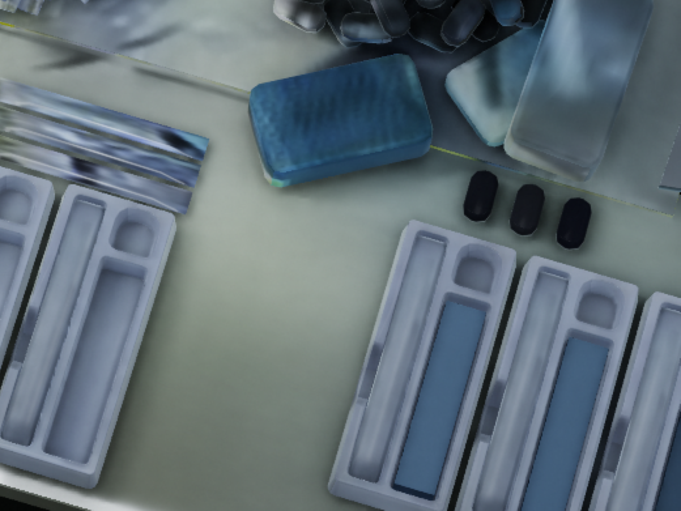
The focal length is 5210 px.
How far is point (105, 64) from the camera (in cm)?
435.6
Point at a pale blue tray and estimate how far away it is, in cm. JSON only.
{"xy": [126, 237], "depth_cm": 429.3}
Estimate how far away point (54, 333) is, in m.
4.232
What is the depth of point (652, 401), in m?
4.229
